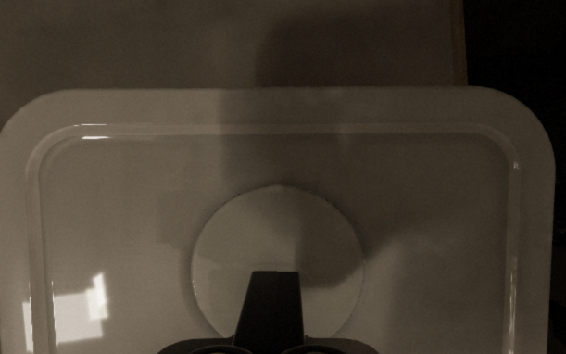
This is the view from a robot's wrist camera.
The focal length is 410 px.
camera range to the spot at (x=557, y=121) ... 78 cm.
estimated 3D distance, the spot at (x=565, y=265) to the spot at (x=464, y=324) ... 119 cm.
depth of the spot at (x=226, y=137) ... 11 cm.
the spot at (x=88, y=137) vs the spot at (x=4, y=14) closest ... The spot at (x=88, y=137).
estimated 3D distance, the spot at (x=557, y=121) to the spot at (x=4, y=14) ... 88 cm.
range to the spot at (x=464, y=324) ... 12 cm.
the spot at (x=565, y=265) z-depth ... 107 cm.
